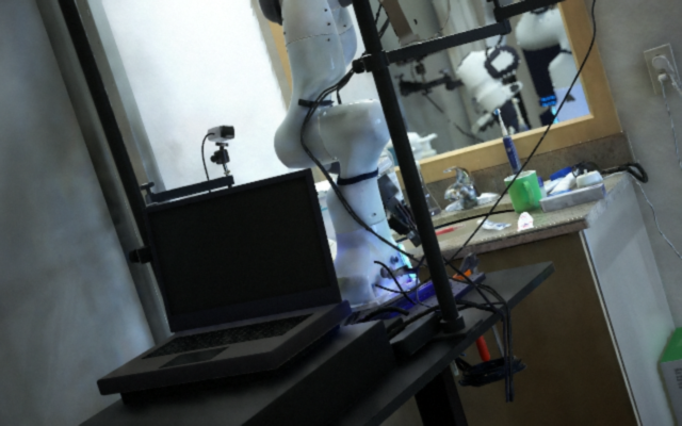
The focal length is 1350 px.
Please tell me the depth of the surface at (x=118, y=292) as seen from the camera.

3.10 m.

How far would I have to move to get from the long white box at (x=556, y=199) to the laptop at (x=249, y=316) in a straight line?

0.94 m.

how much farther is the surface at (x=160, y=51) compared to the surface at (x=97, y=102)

0.71 m.

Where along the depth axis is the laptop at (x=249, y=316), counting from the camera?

2.42 m.

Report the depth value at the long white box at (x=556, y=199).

3.07 m.

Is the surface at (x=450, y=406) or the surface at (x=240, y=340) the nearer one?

The surface at (x=240, y=340).

